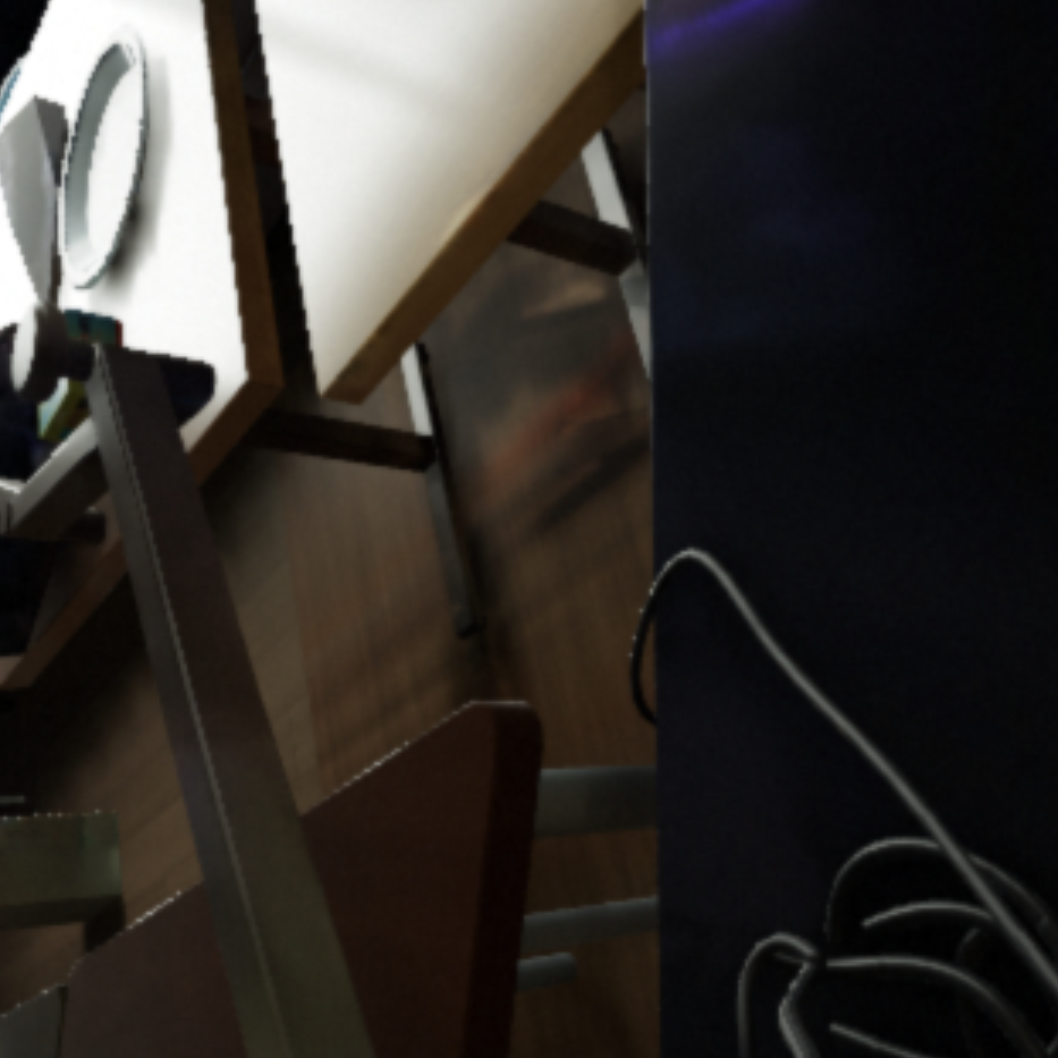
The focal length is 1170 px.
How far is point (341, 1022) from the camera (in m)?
0.284
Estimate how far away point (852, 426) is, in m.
0.321
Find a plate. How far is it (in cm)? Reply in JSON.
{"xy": [124, 110], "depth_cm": 116.3}
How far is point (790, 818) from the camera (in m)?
0.326
